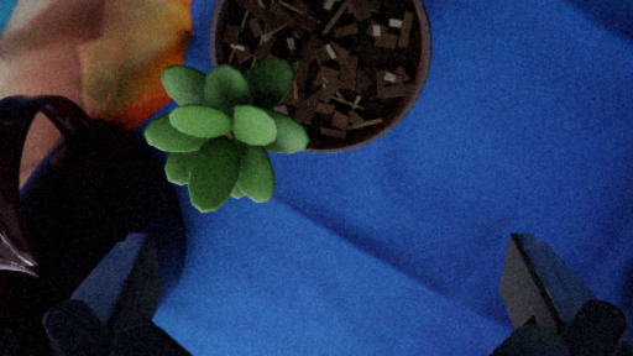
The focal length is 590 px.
The depth of the plant @ (235, 116) is 24.3 centimeters.
Checking the spot at pixel (193, 228) against the spot at pixel (591, 131), the one with less depth is the spot at pixel (591, 131).
The range offset of the spot at pixel (514, 156) beyond the spot at pixel (151, 309) is 27.0 centimeters.
